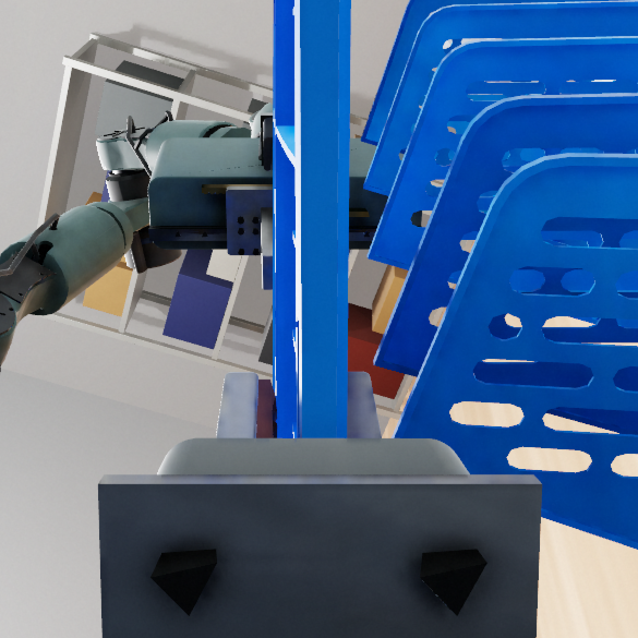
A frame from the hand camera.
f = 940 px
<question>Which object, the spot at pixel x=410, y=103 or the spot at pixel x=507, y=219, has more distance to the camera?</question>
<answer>The spot at pixel x=410, y=103.</answer>
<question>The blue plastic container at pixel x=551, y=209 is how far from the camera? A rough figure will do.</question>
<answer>Around 19 centimetres.</answer>
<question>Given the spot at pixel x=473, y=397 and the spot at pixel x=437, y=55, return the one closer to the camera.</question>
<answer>The spot at pixel x=473, y=397.</answer>
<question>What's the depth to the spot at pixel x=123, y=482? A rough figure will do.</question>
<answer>Around 6 centimetres.</answer>
